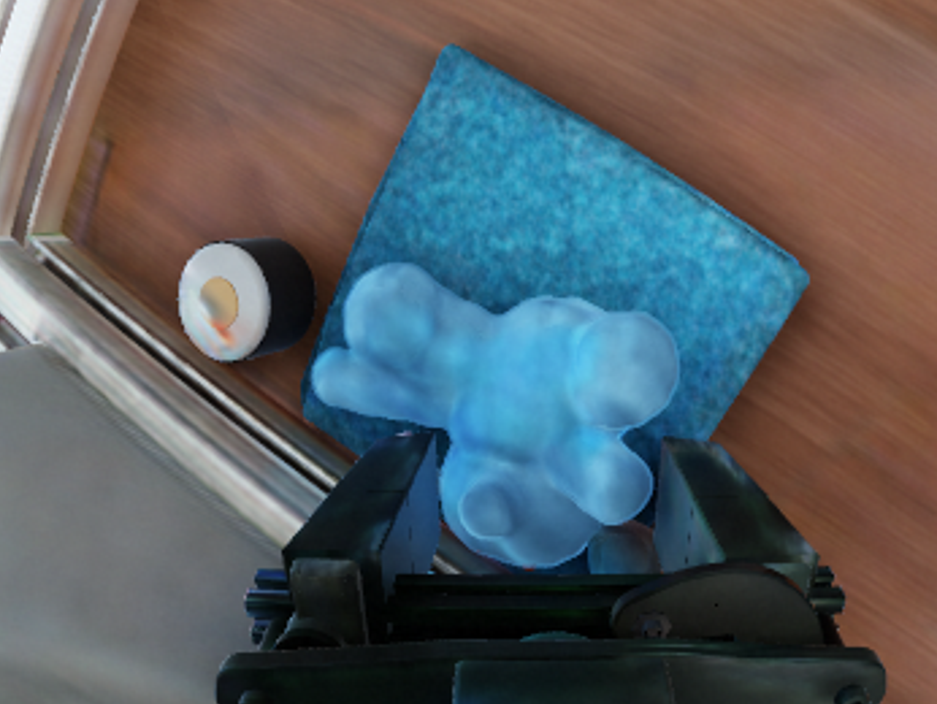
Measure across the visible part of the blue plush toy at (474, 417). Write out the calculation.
Physical size: about 6.9 cm
Edge pixels: (311, 383), (630, 450)
Size in the image = sqrt((630 - 311)^2 + (450 - 383)^2) = 326 px
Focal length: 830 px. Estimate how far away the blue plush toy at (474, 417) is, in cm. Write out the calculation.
Depth = focal length * physical size / size in the image = 830 * 6.9 / 326 = 17.6 cm
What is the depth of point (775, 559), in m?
0.12
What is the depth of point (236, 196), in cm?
22.5
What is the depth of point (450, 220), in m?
0.20
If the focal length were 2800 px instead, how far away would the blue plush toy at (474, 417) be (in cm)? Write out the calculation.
Depth = focal length * physical size / size in the image = 2800 * 6.9 / 326 = 59.3 cm
